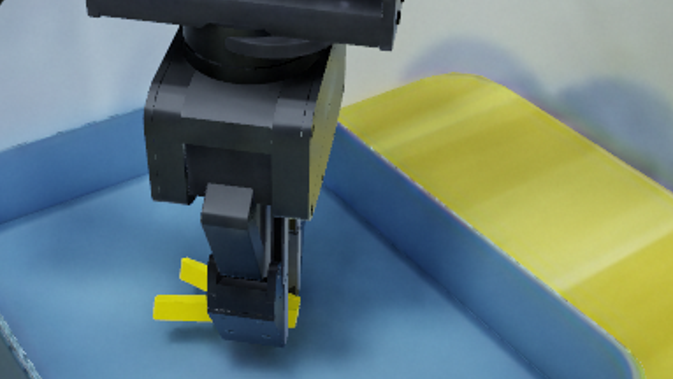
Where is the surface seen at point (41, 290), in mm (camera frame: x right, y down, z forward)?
(-130, 45, 447)

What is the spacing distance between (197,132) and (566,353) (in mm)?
183

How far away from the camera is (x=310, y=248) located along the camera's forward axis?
477 mm

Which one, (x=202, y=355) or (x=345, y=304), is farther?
(x=345, y=304)

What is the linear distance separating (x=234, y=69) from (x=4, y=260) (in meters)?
0.20

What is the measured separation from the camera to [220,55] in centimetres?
31.4

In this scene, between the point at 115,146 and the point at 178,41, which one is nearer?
the point at 178,41

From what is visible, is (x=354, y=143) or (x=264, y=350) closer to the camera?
(x=264, y=350)

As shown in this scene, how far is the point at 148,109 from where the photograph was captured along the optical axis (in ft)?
1.03

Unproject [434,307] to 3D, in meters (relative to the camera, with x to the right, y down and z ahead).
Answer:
(0.043, 0.052, 0.448)

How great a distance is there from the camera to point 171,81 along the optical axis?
319mm

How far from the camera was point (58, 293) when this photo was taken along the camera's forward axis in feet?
1.46

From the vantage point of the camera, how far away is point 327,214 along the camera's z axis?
0.50 m

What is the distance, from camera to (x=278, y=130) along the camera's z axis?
31.0 centimetres

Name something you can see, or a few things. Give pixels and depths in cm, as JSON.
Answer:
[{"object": "yellow plastic clip", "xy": [194, 307], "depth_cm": 41.0}]

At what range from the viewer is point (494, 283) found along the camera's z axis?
1.412ft

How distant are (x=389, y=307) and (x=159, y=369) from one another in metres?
0.10

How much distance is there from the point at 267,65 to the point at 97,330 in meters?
0.17
